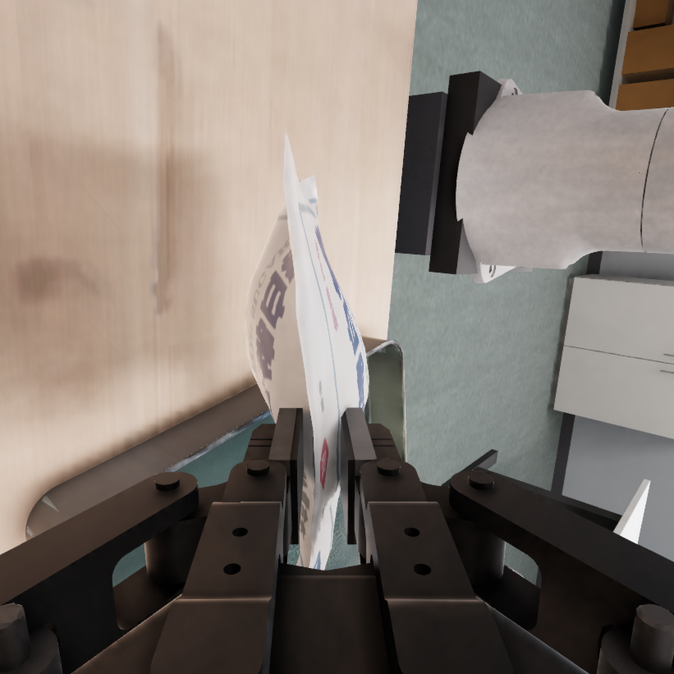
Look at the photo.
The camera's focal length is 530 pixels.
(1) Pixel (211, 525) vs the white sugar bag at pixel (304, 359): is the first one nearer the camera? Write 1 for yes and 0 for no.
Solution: 1
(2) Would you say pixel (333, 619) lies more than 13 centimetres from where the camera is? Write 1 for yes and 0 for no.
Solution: 0
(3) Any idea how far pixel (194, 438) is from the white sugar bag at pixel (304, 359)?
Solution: Estimated: 19.7 centimetres.
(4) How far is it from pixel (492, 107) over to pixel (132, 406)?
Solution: Looks like 40.0 centimetres.
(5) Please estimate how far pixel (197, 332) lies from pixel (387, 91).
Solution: About 23.9 centimetres, straight-line.
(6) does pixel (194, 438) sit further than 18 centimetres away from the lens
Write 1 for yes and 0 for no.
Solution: 1
